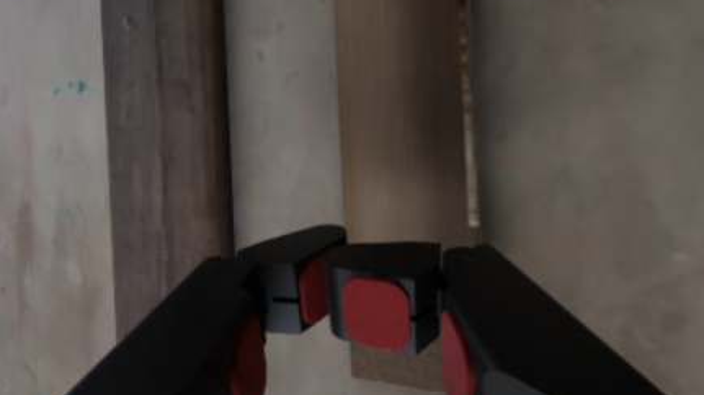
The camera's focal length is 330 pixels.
Taking depth into account, the spot at pixel (487, 126) and the spot at pixel (673, 46) are 4 in apart.
The z-distance from the camera to the spot at pixel (673, 46) is 7 in.
Along the camera's viewing axis, the spot at pixel (15, 46) is 18 in out.
In camera coordinates, the spot at pixel (138, 22) has a depth of 11 in.
Looking through the camera, the spot at pixel (701, 201) is about 7 in away.
The spot at pixel (237, 221) and the spot at pixel (487, 126) differ in depth, and the closer of them is the spot at pixel (487, 126).
